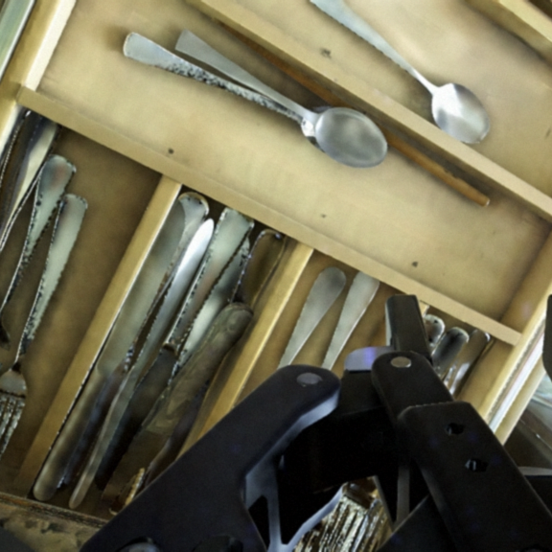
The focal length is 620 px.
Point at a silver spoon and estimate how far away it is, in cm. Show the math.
Pixel: (340, 133)
Edges: (180, 35), (384, 158)
Size in pixels = sqrt((384 - 180)^2 + (158 - 35)^2) = 238 px
Real size ≈ 14.7 cm
Distance from the camera = focal length * real size / size in pixels = 620 * 14.7 / 238 = 38.3 cm
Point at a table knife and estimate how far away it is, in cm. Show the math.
Pixel: (120, 343)
Edges: (41, 500), (183, 209)
Size in pixels = sqrt((183 - 41)^2 + (500 - 209)^2) = 324 px
Real size ≈ 22.3 cm
Distance from the camera = focal length * real size / size in pixels = 620 * 22.3 / 324 = 42.7 cm
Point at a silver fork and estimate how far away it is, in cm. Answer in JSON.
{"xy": [69, 219], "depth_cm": 38.8}
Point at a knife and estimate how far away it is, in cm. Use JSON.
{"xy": [164, 426], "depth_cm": 42.5}
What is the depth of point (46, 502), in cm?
43.2
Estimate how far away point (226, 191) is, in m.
0.38
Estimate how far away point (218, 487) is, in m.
0.09
